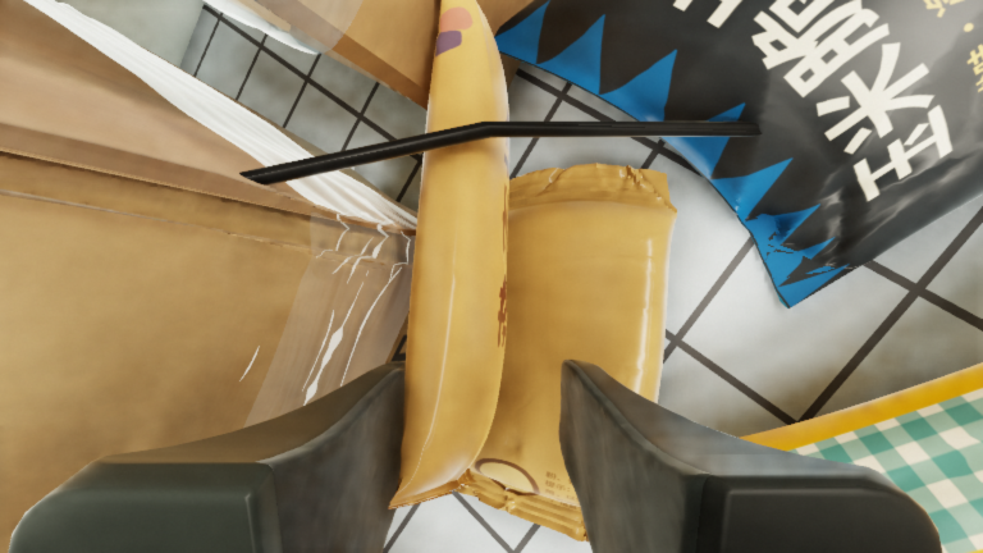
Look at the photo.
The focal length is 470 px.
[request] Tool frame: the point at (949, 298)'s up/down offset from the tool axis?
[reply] 23 millimeters up
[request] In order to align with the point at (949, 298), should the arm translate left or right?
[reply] right
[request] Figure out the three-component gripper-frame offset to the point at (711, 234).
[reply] 70 millimeters right, 36 millimeters up, 41 millimeters forward
